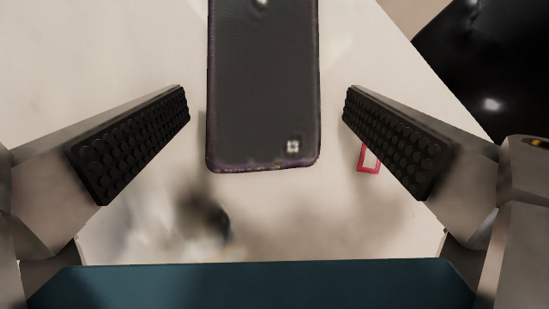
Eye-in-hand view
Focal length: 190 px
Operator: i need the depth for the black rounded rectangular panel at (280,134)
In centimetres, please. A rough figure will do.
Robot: 14
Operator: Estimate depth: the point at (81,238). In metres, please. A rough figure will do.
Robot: 0.13
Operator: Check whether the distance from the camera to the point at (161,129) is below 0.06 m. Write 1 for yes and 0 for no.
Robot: 0
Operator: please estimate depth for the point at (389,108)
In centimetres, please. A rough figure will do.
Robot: 8
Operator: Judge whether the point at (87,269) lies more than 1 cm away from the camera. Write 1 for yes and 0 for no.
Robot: 1
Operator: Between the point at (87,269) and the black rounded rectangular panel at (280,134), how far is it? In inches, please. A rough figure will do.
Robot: 5
